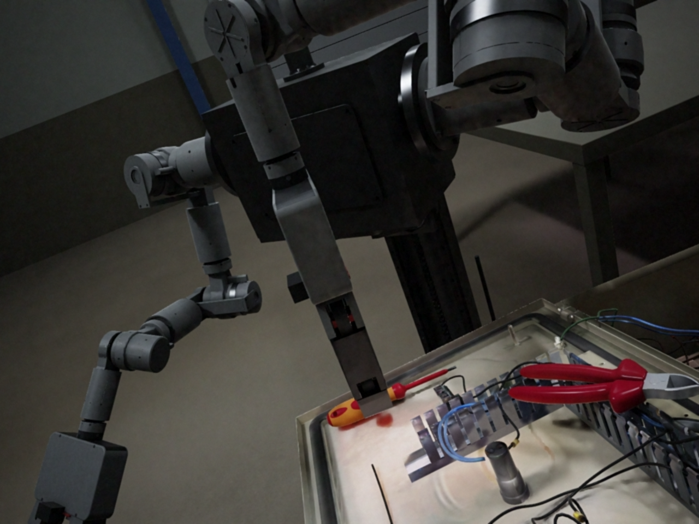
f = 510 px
Q: What's the 3D distance the red handled cutting pliers located at (641,387) to the point at (207,192) in inches?
A: 35.7
Q: What depth does the camera see the red handled cutting pliers located at (641,387) at in inches?
A: 16.1
Q: Pick the nearer of the point at (438,40) and the point at (265,178).
A: point at (438,40)
Q: Is it the point at (693,304) or the point at (207,192) that's closer to the camera?
A: point at (693,304)
Q: Where along the depth axis is the point at (449,320), counting from the camera in inches?
A: 46.9
Q: How much distance separates the camera from the point at (616,362) in inches?
A: 21.0
Q: For this image, determine the depth of the point at (350,102). I need it in inches.
A: 26.7
Q: For the log: distance between the point at (449,320) and the point at (350,102) in inches?
A: 26.2
